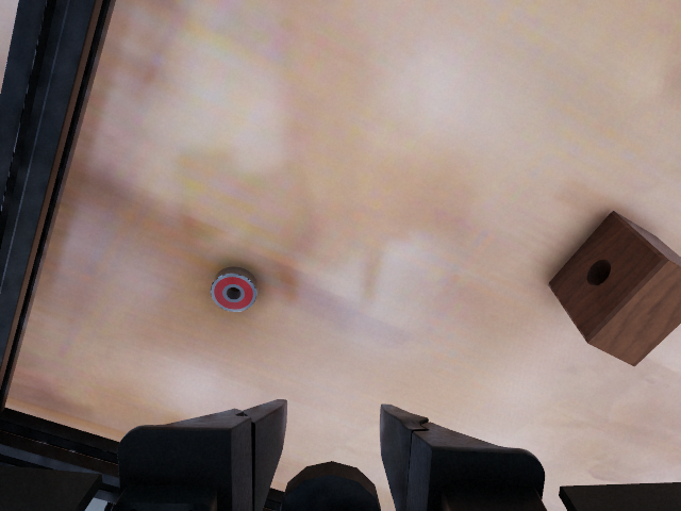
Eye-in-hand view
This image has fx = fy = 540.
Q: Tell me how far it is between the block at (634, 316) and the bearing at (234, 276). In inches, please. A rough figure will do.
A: Roughly 6 inches.
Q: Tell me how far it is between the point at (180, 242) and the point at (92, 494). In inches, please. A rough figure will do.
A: Roughly 4 inches.
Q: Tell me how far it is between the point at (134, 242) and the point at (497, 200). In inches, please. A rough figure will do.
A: Roughly 6 inches.
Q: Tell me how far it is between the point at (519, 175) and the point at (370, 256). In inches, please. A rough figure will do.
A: Roughly 3 inches.
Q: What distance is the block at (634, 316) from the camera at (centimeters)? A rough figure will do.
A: Roughly 19 centimeters.
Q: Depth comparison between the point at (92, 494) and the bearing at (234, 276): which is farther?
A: The bearing at (234, 276).
